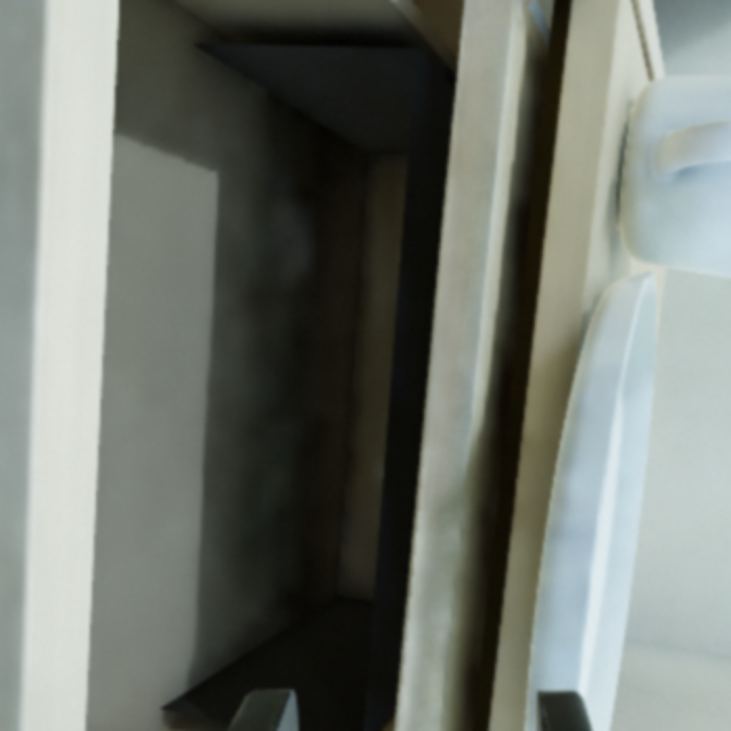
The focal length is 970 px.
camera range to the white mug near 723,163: 389 mm
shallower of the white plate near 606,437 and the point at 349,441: the white plate near 606,437
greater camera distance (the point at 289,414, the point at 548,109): the point at 289,414
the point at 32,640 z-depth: 175 mm
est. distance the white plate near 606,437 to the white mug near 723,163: 143 mm
